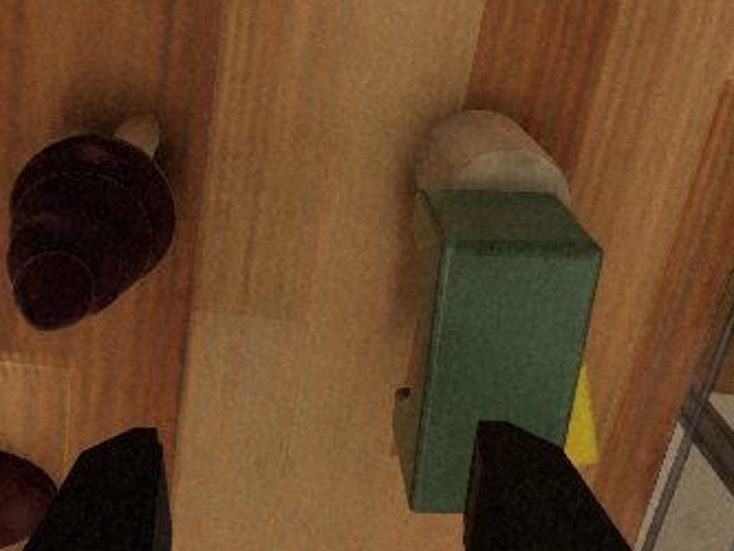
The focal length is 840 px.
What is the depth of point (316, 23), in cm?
19.3
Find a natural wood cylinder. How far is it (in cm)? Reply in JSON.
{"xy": [459, 139], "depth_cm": 18.5}
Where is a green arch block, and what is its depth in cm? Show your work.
Position in the image: (490, 283)
Edge pixels: (419, 345), (581, 363)
Span in pixels = √((581 - 419)² + (363 - 345)²) = 163 px
Physical span ≈ 3.0 cm
Depth = focal length · physical span / span in pixels = 840 · 3.0 / 163 = 15.5 cm
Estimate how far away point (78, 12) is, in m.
0.191
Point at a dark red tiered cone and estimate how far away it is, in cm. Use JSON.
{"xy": [58, 263], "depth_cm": 13.8}
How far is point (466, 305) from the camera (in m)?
0.153
